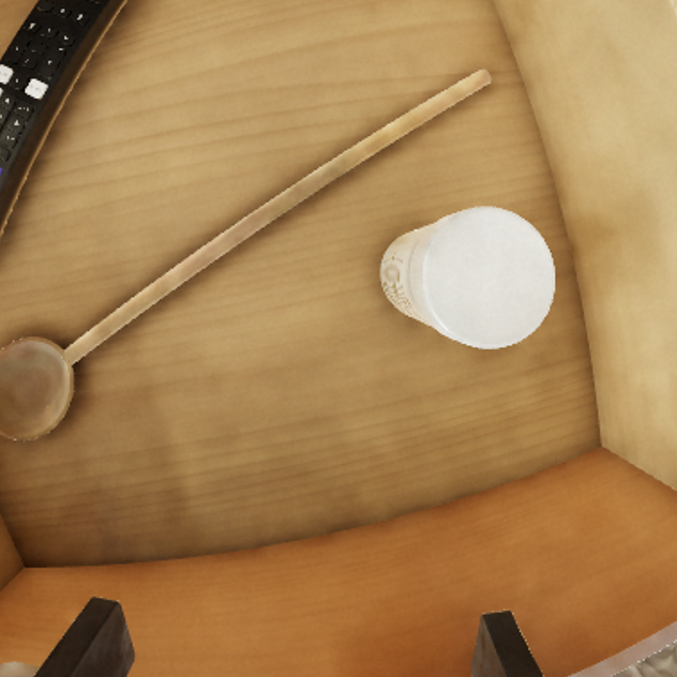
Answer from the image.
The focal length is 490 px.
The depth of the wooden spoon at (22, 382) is 20.1cm.
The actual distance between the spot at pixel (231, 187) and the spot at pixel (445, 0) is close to 13.7cm.
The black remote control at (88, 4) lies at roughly 16.3cm from the camera.
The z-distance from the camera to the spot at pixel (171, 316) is 20.4cm.
